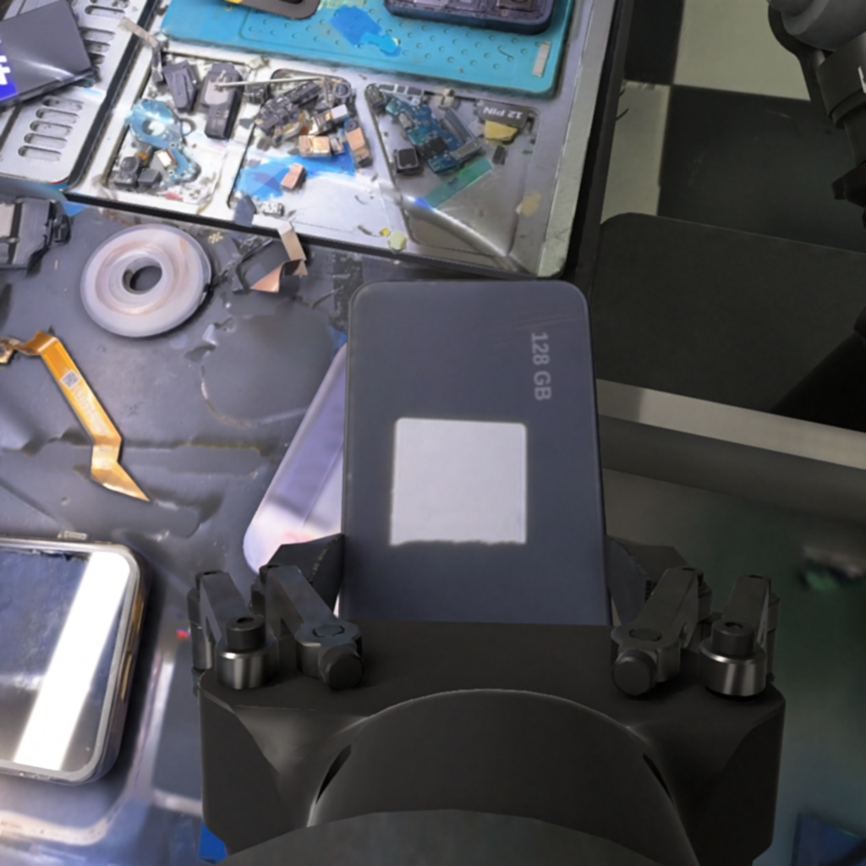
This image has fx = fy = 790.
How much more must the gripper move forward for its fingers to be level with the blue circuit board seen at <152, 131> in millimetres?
124 millimeters

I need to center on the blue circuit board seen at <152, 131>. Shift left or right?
left

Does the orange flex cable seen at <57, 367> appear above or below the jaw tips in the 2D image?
above

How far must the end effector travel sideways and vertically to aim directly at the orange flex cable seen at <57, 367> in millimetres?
left by 166 millimeters / up by 46 millimeters

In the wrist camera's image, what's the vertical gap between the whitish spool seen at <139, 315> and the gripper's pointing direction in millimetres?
up by 67 millimeters

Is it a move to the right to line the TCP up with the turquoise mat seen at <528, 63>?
yes

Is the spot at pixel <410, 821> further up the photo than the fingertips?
no

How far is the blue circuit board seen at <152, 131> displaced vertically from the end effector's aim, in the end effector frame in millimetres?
up by 145 millimeters

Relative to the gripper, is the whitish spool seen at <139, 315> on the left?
yes

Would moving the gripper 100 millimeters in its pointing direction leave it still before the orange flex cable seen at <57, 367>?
no

